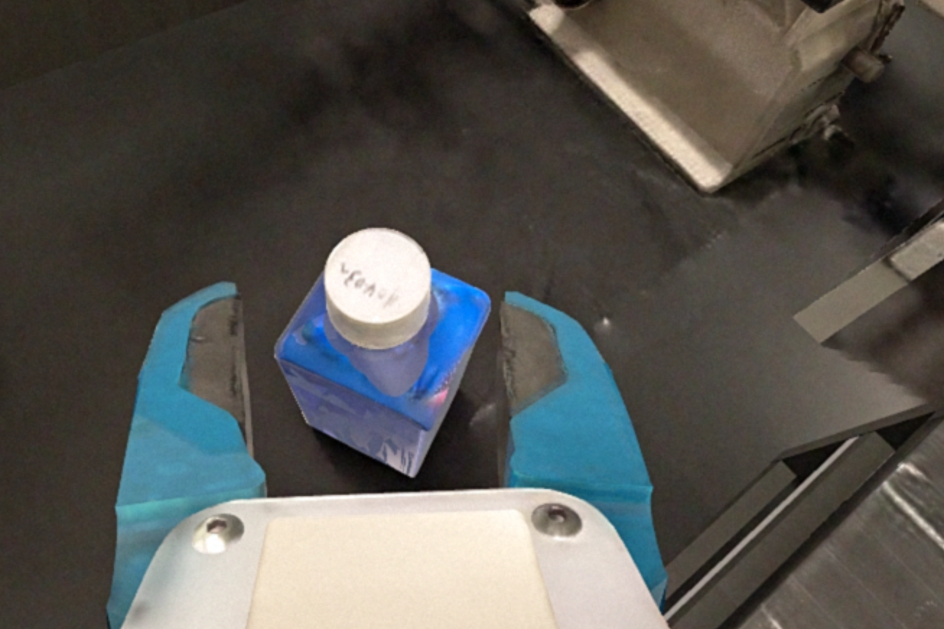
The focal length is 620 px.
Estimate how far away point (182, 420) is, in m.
0.117
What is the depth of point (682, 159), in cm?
46.6
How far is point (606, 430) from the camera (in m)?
0.119
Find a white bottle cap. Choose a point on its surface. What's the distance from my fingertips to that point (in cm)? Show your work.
Where the fingertips would meet: pixel (374, 319), depth ≈ 19.4 cm
White bottle cap: pixel (397, 274), depth ≈ 22.3 cm
Ahead = object depth - fingertip depth = 22.3 - 19.4 = 2.9 cm
Right of the fingertips ≈ 0.8 cm
Down from the fingertips ≈ -1.3 cm
Distance = √(ahead² + right² + down²) = √(2.9² + 0.8² + (-1.3)²) = 3.3 cm
